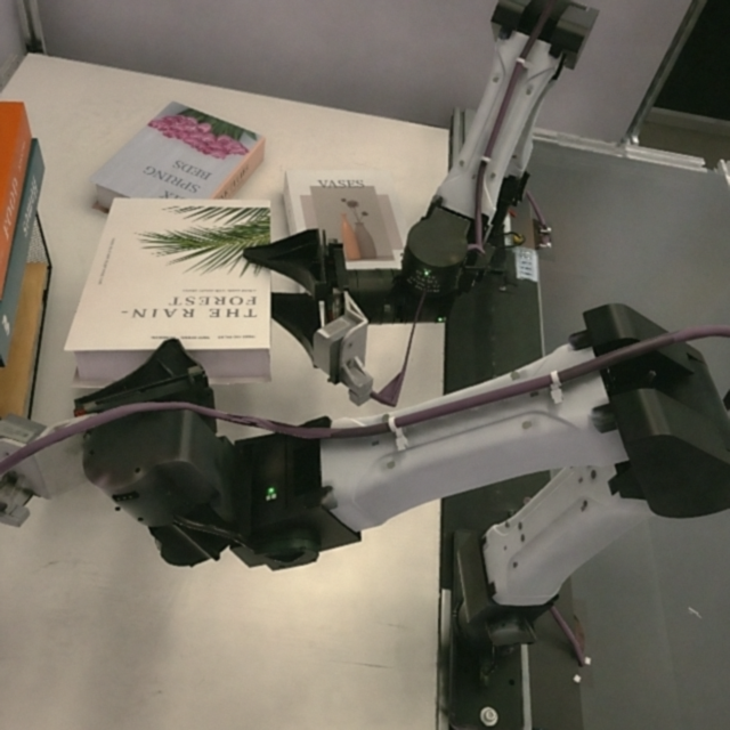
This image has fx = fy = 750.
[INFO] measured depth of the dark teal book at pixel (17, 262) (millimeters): 705
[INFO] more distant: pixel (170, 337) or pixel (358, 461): pixel (170, 337)
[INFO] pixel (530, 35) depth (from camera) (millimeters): 717
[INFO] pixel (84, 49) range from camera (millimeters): 1316
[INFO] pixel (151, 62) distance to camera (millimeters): 1323
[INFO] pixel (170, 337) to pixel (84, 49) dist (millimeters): 898
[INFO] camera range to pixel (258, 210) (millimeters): 845
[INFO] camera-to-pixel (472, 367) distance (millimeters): 972
